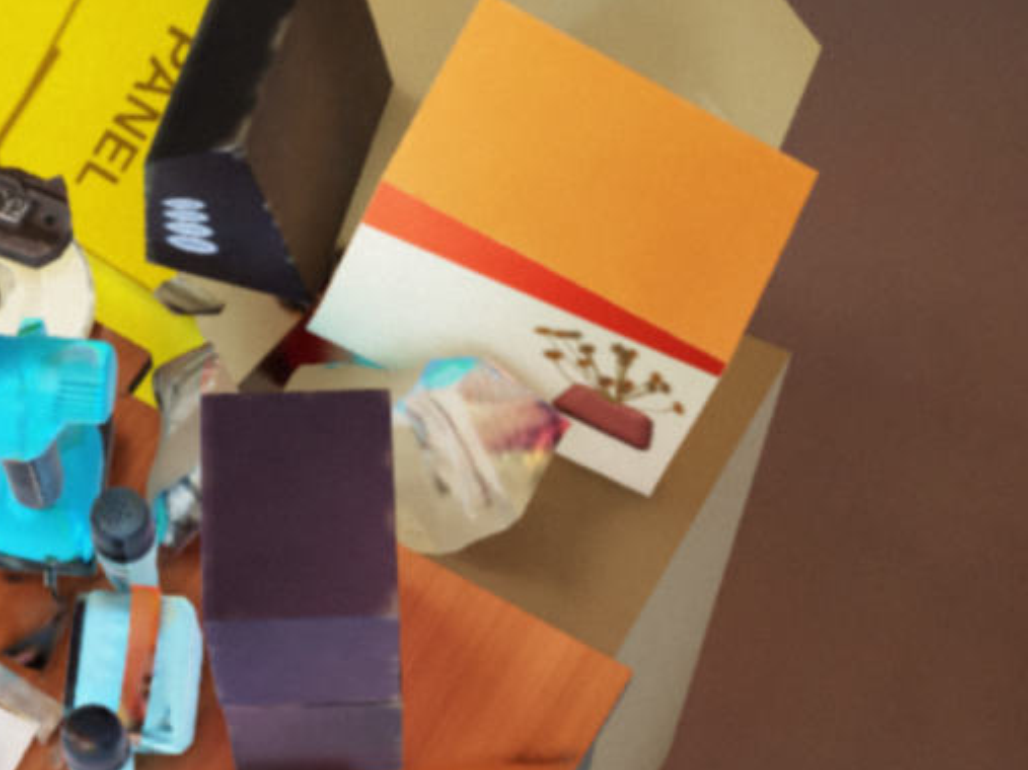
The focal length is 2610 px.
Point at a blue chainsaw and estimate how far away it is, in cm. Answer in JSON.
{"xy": [47, 471], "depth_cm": 158.2}
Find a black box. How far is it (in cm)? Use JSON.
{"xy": [244, 128], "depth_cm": 159.8}
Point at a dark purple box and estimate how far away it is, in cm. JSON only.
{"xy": [264, 509], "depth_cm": 141.2}
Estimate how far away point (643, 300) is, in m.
1.597
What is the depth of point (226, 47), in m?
1.620
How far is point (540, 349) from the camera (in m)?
1.670
